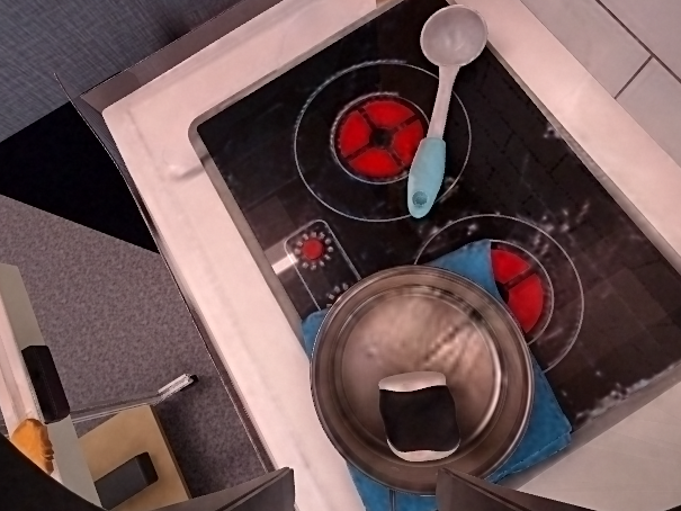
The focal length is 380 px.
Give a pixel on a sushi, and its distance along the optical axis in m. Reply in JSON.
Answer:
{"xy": [412, 397], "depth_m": 0.162}

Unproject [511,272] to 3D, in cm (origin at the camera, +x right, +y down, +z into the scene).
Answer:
(9.3, 1.0, 20.3)

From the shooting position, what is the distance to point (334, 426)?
0.558 ft

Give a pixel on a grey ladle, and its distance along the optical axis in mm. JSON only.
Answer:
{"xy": [462, 26], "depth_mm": 229}

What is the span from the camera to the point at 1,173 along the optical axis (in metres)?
0.362

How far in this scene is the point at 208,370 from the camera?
87.4 cm

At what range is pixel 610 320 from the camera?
0.190m

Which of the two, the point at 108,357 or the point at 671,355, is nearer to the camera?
the point at 671,355

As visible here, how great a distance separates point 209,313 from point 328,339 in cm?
8.4

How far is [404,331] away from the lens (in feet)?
0.647

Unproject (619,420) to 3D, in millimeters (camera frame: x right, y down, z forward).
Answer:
(137, 81, 180)

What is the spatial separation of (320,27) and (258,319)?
0.657 feet

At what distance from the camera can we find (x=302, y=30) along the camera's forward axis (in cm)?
26.5

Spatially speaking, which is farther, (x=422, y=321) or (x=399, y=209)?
(x=399, y=209)

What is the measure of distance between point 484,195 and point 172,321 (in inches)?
34.12

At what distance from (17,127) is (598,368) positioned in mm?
464

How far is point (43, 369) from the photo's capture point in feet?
0.771

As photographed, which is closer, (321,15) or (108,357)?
(321,15)

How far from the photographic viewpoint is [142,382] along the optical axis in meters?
0.892
